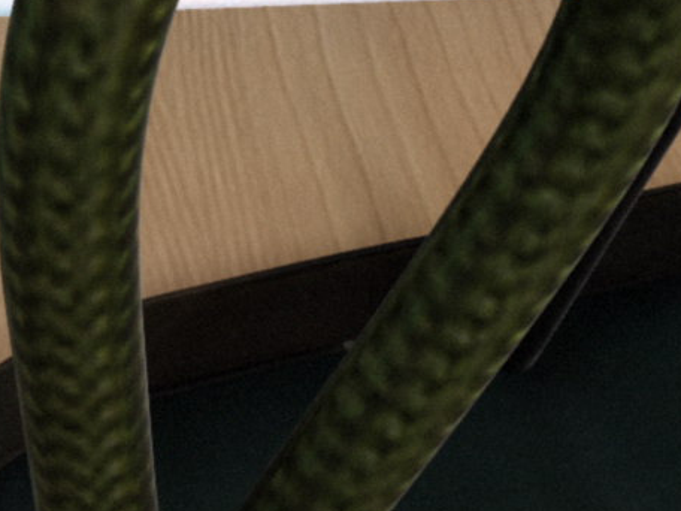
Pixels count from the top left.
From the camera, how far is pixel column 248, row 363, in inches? 10.9
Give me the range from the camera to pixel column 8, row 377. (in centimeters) 23.5
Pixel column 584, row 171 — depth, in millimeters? 74
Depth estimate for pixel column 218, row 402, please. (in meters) 0.272
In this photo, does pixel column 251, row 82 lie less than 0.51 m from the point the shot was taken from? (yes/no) Yes.
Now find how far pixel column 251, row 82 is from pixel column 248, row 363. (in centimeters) 7.6
